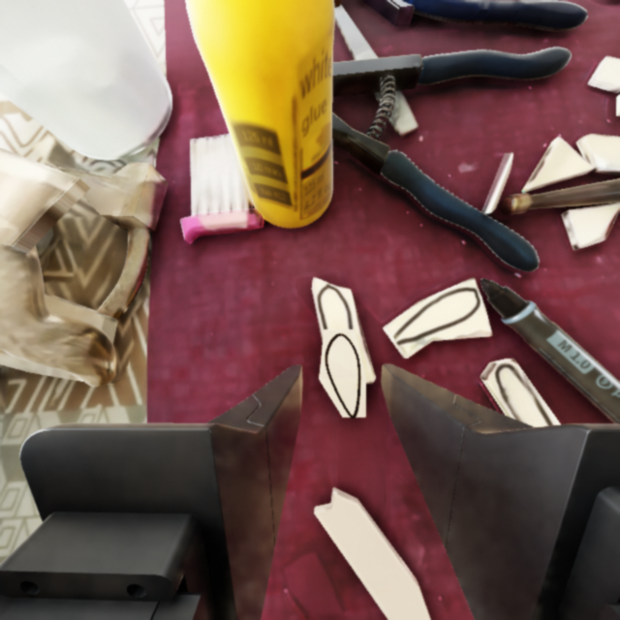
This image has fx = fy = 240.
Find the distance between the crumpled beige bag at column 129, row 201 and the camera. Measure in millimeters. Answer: The distance between the lens and the crumpled beige bag at column 129, row 201 is 126 millimeters.
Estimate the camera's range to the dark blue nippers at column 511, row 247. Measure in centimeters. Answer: In camera coordinates, the dark blue nippers at column 511, row 247 has a depth of 12.5 centimeters.
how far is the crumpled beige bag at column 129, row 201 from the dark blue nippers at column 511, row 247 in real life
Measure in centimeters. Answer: Measured in 3D, the distance from the dark blue nippers at column 511, row 247 to the crumpled beige bag at column 129, row 201 is 20.2 centimeters.
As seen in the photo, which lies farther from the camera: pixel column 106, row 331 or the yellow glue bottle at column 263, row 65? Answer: Depth comparison of pixel column 106, row 331 and the yellow glue bottle at column 263, row 65: the farther is pixel column 106, row 331.
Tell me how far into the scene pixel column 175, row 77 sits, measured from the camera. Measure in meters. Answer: In camera coordinates, pixel column 175, row 77 has a depth of 0.162 meters.
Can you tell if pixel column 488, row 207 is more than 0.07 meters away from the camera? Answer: yes
